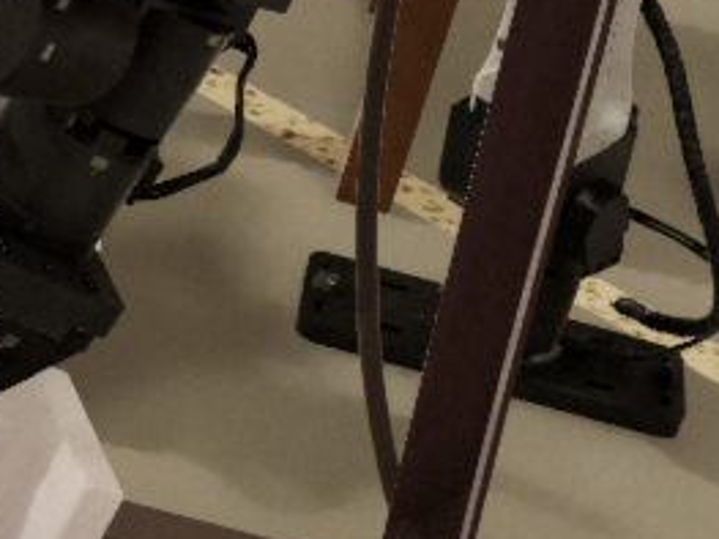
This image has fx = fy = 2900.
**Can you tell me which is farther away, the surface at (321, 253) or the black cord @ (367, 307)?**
The surface at (321, 253).

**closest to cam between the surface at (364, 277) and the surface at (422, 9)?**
The surface at (364, 277).

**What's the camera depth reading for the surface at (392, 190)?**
1544 millimeters.

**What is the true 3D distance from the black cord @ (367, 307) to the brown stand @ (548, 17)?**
143 millimeters.

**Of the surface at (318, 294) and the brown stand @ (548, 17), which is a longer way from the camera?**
The surface at (318, 294).

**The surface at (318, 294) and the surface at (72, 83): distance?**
449 millimeters.

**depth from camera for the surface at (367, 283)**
1021 millimeters.

